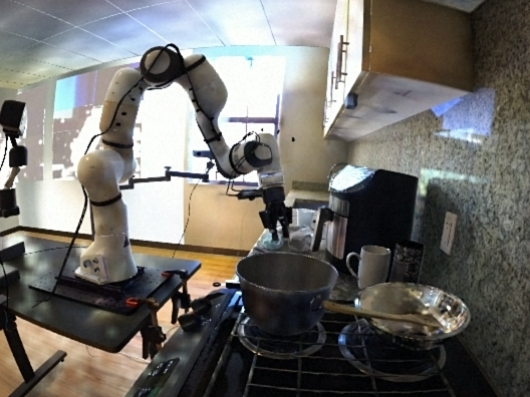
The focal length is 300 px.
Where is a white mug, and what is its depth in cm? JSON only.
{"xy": [374, 265], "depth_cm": 80.9}
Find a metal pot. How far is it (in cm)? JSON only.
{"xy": [285, 300], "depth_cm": 47.9}
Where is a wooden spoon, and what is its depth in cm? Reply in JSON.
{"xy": [348, 309], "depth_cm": 49.1}
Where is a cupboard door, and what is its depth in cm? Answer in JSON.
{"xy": [361, 46], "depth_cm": 59.5}
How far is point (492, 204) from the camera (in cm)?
53.5
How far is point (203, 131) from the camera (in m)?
0.859
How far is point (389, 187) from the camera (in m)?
0.860
